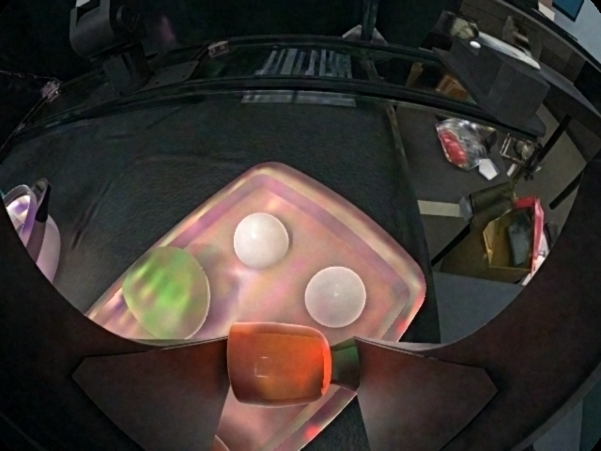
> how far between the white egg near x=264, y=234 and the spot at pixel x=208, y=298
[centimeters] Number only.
4.7
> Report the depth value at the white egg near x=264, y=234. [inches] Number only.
5.6
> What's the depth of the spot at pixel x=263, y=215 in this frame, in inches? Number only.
5.9
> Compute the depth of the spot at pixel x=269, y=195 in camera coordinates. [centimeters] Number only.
18.2
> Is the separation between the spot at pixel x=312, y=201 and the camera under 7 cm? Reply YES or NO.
NO
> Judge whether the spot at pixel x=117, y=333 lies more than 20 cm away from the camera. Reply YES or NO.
NO
